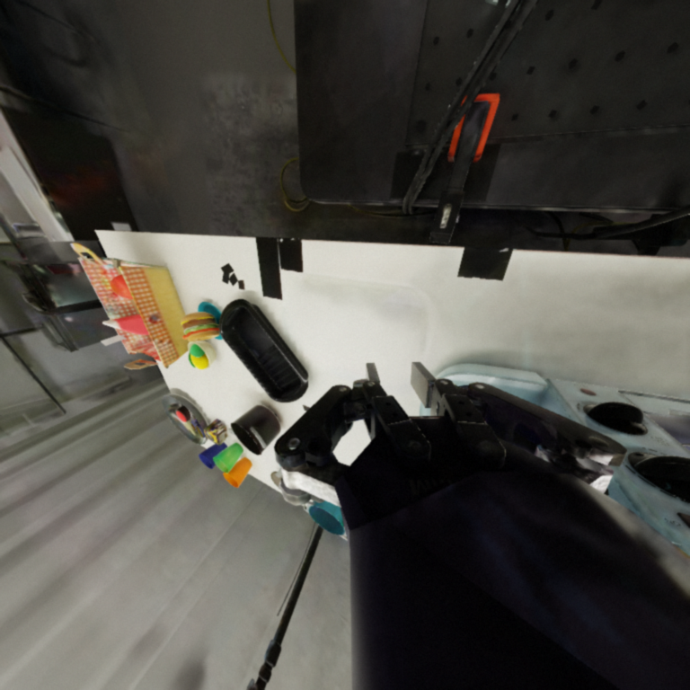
Prompt: What distance is the black pot at pixel x=258, y=437 from the camera at?
(A) 48.2cm
(B) 98.2cm
Response: (A) 48.2cm

Prompt: I'd like the distance from the camera to the large grey plate at pixel x=169, y=401.
(A) 44.4cm
(B) 85.4cm
Response: (B) 85.4cm

Prompt: What is the distance between the camera and the toy hamburger at pixel x=197, y=323?
(A) 45.2cm
(B) 28.5cm
Response: (A) 45.2cm

